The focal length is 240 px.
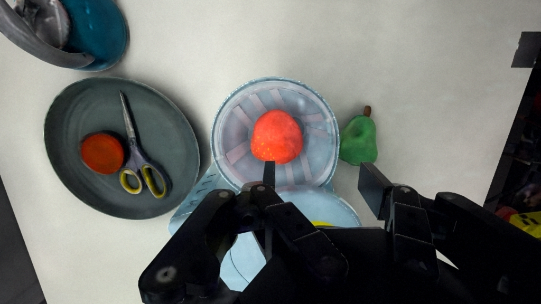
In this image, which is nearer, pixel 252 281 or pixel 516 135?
pixel 252 281

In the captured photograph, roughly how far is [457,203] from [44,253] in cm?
72.1

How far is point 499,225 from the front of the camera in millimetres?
92

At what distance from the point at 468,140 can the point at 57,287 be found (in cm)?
89.1

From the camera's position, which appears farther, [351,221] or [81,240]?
[81,240]

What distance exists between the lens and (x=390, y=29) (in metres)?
0.35

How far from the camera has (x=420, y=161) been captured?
41.5 centimetres

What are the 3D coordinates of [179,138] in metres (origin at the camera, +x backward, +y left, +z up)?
(-0.411, 0.157, 0.024)

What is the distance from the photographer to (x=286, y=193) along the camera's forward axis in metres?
0.21

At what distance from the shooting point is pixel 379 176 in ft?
0.46

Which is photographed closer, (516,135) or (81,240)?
(81,240)

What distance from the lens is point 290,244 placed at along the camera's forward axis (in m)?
0.08

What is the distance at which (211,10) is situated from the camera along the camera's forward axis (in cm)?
35.1

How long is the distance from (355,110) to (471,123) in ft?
0.63

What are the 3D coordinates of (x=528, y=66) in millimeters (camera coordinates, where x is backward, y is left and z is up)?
(-361, -393, 130)

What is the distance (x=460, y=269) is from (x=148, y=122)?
0.43 metres

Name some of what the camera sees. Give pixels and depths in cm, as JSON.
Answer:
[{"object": "toy fruit", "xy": [280, 133], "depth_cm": 20.6}, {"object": "teal kettle", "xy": [98, 46], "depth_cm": 33.1}, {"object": "red disc", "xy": [99, 160], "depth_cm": 40.1}, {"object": "green toy pear", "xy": [350, 151], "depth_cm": 34.8}, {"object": "scissors", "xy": [132, 150], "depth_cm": 40.8}]

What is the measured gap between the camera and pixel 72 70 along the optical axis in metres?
0.38
